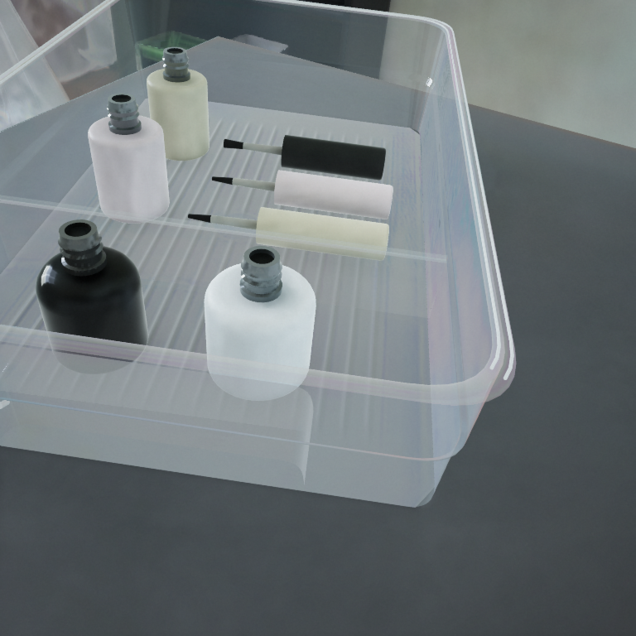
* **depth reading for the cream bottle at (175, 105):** 29.3 cm.
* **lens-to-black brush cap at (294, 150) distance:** 30.5 cm.
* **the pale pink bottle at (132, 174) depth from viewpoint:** 25.2 cm.
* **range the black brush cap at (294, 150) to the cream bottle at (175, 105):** 6.1 cm.
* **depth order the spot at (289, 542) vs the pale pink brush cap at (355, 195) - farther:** The pale pink brush cap at (355, 195).
